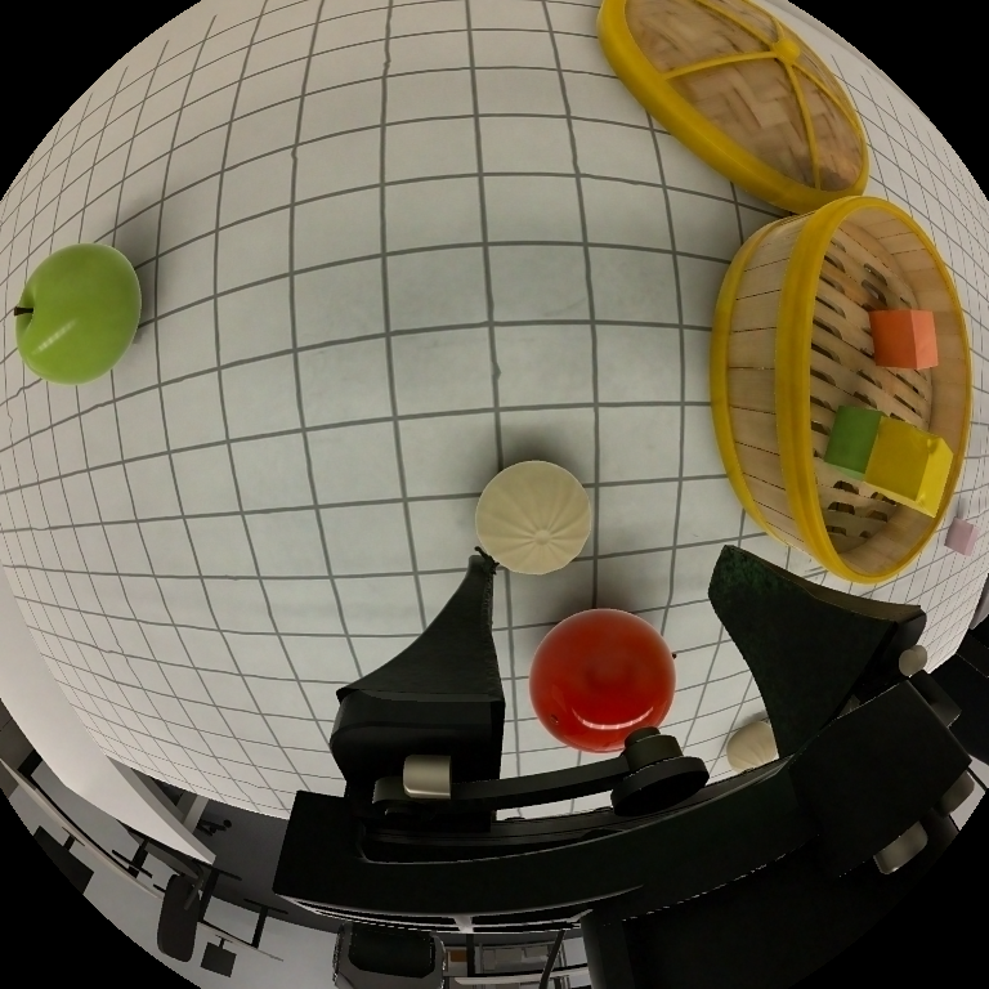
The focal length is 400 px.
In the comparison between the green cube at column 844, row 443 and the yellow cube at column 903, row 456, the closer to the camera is the yellow cube.
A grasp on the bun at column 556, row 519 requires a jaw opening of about two inches.
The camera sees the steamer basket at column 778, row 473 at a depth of six inches.
